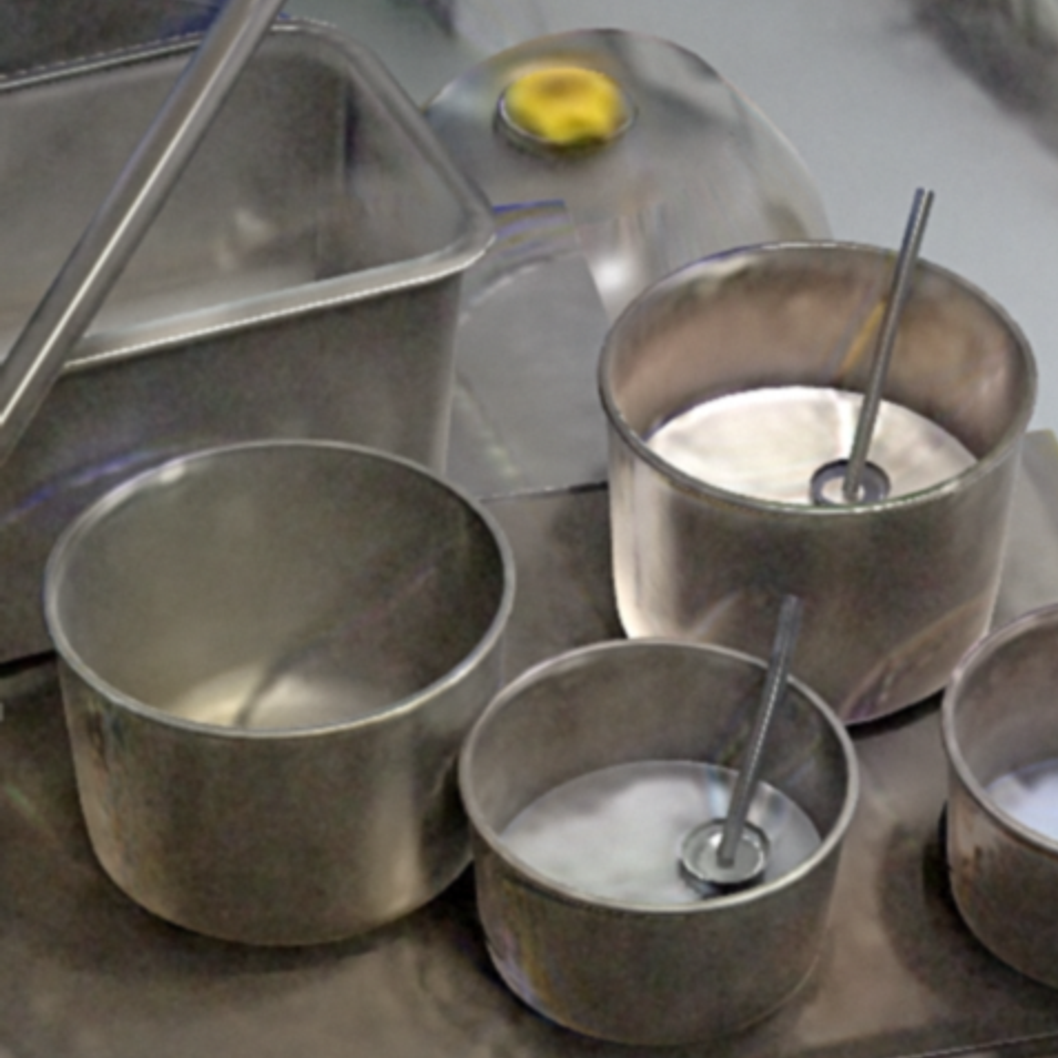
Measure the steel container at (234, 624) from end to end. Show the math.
Actual span ≈ 18.4 cm
Edge pixels: (277, 439), (277, 944)
Span in the image = 944 − 439 = 505 px
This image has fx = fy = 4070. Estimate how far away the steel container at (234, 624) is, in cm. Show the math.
Depth = focal length × actual span / span in the image = 4070 × 18.4 / 505 = 148.3 cm
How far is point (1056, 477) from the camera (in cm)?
164.3
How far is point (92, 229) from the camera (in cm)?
132.5
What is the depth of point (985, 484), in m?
1.46
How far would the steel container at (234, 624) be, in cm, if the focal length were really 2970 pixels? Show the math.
Depth = focal length × actual span / span in the image = 2970 × 18.4 / 505 = 108.2 cm
